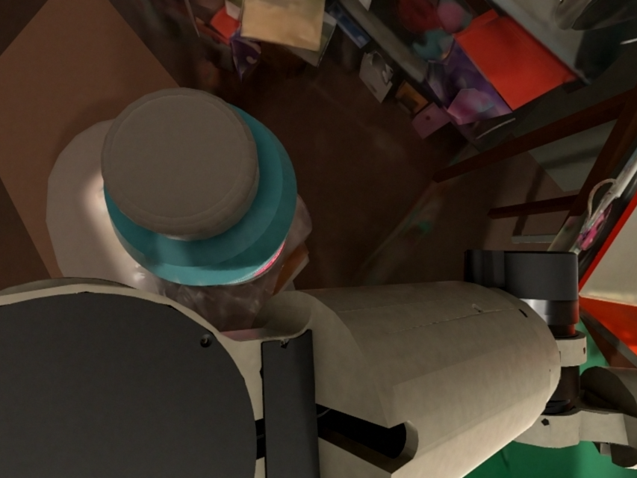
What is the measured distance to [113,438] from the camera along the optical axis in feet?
0.273

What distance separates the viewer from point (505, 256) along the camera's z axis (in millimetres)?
252

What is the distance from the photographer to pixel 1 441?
2.73 inches

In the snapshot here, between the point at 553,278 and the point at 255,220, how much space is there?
212 millimetres

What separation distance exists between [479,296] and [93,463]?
186 mm

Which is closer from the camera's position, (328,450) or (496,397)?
(328,450)

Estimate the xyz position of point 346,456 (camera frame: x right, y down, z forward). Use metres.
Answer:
(0.009, 0.074, 0.113)

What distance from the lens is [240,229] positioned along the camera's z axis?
0.675 ft

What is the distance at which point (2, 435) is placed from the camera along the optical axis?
0.229 feet

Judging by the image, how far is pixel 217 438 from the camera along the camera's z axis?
0.330 ft

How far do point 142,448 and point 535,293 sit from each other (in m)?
0.256

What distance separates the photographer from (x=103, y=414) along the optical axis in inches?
3.24

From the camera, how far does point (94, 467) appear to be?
80 millimetres

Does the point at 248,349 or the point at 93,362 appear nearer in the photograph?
the point at 93,362

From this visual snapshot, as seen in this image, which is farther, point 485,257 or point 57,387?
point 485,257

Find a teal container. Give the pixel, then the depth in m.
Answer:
(243, 269), 0.225 m

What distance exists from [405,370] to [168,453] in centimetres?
7.9

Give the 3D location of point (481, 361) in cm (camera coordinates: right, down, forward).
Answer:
(6.9, 5.3, 14.6)
